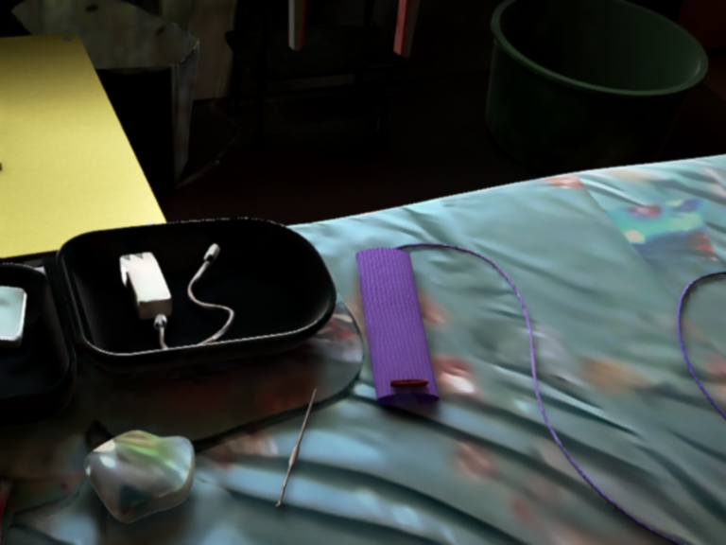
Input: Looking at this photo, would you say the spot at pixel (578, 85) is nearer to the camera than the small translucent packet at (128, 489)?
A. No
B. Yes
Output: A
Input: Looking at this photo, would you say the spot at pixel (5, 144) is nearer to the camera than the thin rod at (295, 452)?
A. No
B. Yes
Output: A
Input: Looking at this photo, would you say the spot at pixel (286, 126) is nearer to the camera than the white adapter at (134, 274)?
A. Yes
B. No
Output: B
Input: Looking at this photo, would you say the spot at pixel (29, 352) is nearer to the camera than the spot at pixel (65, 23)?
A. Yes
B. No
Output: A
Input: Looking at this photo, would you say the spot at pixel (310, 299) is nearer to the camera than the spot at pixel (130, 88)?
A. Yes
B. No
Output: A
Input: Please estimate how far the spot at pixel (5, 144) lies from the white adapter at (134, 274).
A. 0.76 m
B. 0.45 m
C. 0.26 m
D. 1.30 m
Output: B
